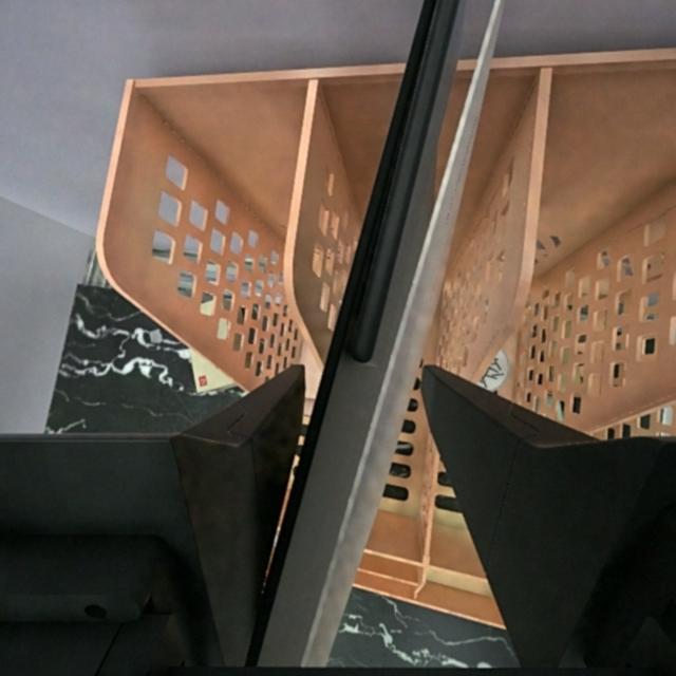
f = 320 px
Of point (484, 499) and the flat black-grey slab near (315, 579), the one in front from the camera's view is point (484, 499).
Point (117, 302) lies at roughly 0.458 m from the camera.
The z-distance from the camera to point (290, 372) is 0.099 m.
In camera coordinates, point (635, 98) has a depth of 0.115 m.
Seen from the camera, of point (344, 98) and point (0, 626) the further one is point (344, 98).
